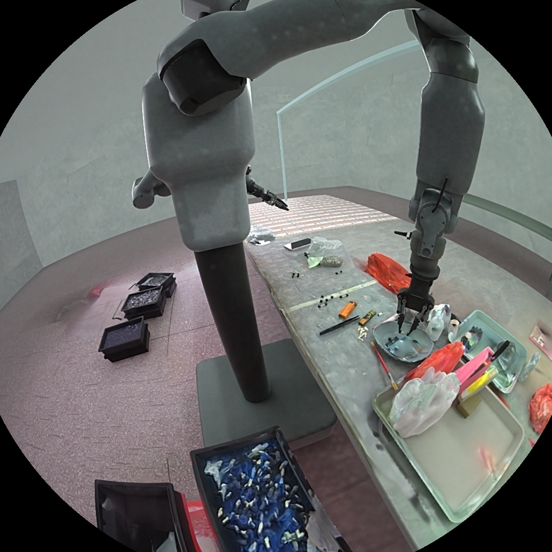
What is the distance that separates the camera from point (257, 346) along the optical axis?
675 mm

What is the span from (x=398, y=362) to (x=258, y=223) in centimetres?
130.0

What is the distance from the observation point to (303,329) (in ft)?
1.874

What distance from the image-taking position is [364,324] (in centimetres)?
54.7

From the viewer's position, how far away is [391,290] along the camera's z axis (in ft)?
2.203

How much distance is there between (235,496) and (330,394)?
40.4 cm

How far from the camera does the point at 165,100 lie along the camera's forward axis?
22.3cm

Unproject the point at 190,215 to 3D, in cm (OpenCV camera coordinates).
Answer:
(-16.3, -11.5, 37.2)

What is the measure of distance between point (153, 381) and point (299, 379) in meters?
1.057

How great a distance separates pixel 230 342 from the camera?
0.616m

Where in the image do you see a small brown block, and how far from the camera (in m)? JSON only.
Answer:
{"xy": [467, 399], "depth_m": 0.266}

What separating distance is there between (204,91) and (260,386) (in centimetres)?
88.9

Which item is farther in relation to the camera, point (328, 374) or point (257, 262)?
point (257, 262)

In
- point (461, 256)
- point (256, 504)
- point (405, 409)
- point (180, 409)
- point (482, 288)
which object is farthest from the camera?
point (180, 409)

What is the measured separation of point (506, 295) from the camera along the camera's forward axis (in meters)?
0.524

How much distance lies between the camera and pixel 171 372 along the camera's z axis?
1.282m

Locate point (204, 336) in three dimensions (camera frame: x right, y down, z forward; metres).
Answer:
(-0.571, 0.481, 1.594)

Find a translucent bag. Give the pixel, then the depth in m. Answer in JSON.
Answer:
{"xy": [428, 408], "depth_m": 0.235}
